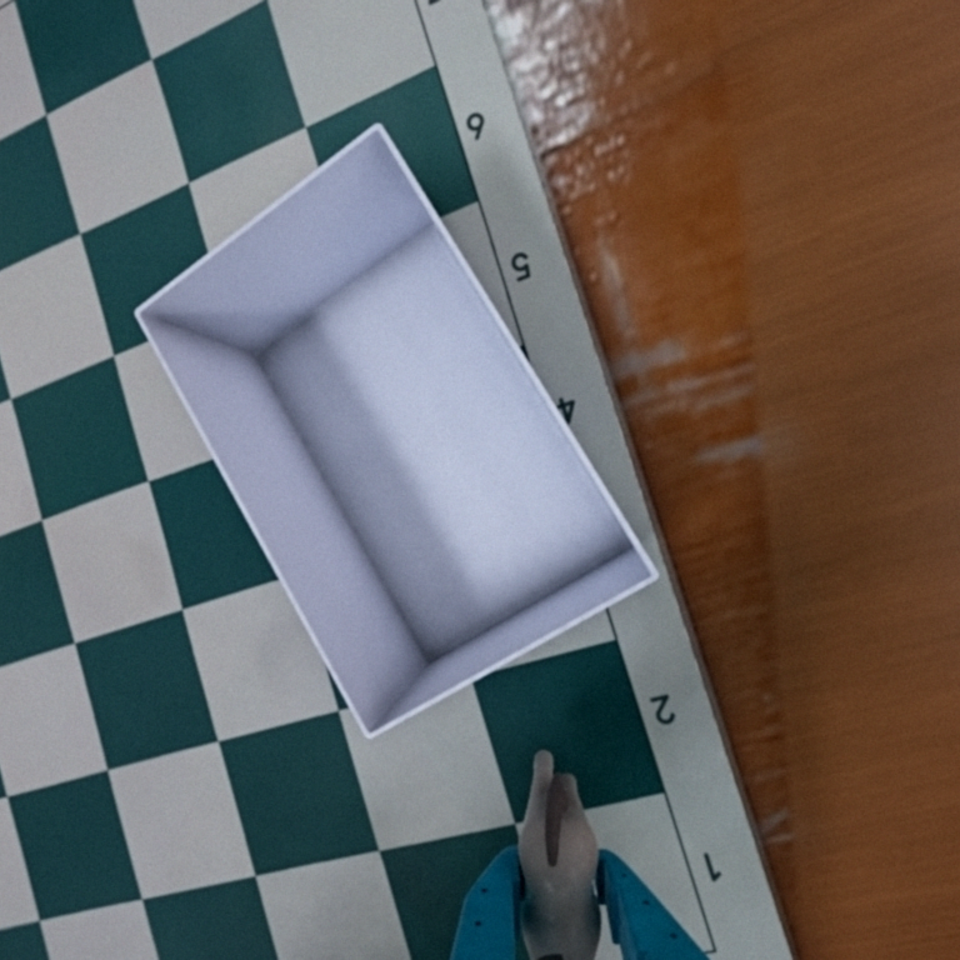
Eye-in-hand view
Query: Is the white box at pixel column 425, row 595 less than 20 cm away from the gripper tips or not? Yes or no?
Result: Yes.
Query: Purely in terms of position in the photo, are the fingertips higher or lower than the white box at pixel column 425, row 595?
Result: Lower.
